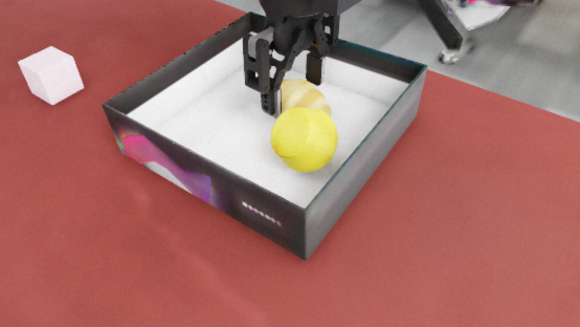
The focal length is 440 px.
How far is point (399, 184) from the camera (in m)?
0.453
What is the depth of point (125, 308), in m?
0.360
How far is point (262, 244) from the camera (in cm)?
40.3
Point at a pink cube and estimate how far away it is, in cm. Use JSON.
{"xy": [47, 73], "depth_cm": 55.3}
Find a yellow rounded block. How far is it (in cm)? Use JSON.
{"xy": [293, 131], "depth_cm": 43.6}
